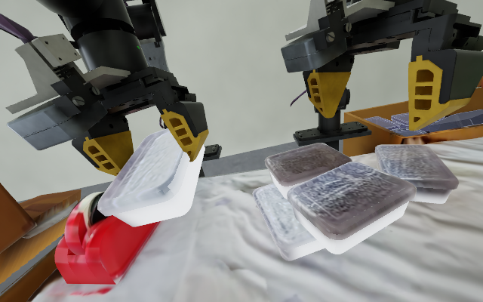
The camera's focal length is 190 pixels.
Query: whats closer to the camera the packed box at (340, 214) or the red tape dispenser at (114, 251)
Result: The packed box
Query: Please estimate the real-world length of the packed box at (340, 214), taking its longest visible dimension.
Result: 13.3 cm
